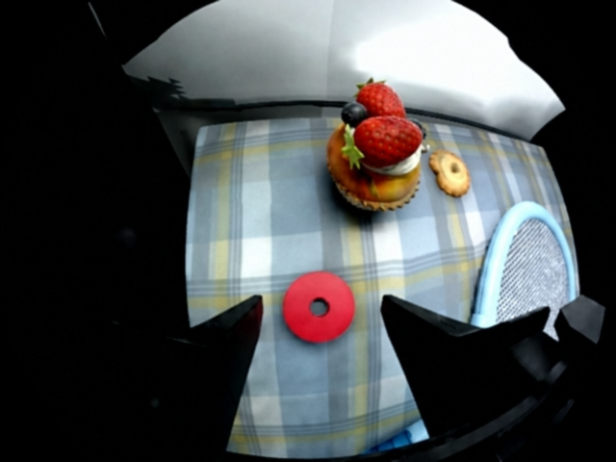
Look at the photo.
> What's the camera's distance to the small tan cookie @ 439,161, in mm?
roughly 155 mm
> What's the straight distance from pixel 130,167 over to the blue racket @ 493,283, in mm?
roughly 744 mm
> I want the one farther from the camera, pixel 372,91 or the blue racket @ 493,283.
the blue racket @ 493,283
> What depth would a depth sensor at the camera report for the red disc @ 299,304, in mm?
roughly 125 mm
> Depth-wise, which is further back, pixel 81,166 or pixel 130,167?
pixel 130,167
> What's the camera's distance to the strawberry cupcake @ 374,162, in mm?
roughly 92 mm
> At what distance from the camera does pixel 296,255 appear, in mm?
roughly 141 mm
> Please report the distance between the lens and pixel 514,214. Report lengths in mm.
roughly 136 mm
